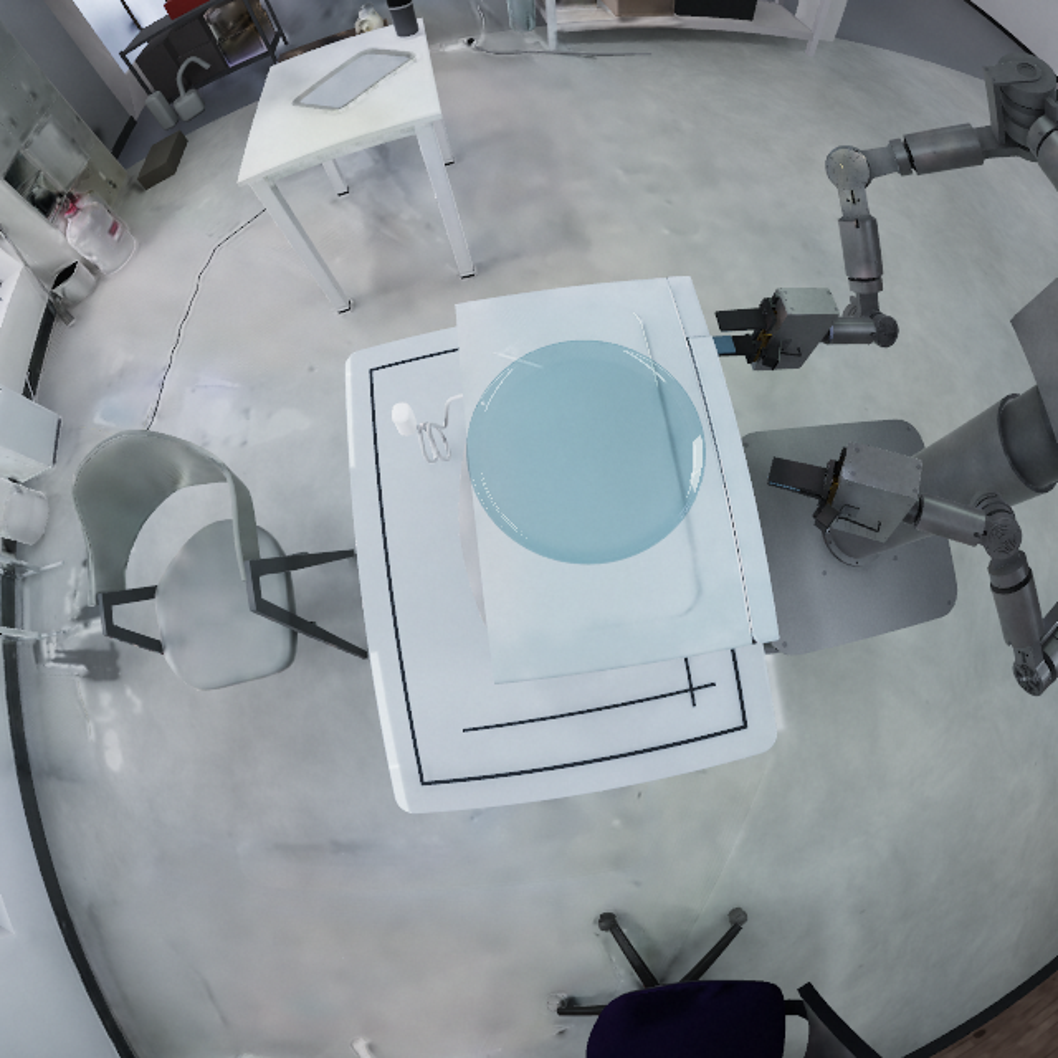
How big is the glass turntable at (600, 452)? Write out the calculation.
Real size ≈ 24.8 cm
Edge pixels: (466, 452), (705, 452)
Size in pixels = 705 - 466 = 239 px
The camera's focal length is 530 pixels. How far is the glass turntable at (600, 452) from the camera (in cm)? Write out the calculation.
Distance = focal length * real size / size in pixels = 530 * 24.8 / 239 = 55.0 cm
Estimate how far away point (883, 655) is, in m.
1.420
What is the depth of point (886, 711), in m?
1.380
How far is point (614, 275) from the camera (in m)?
1.772
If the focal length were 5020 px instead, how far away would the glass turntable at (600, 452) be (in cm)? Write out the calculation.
Distance = focal length * real size / size in pixels = 5020 * 24.8 / 239 = 520.9 cm
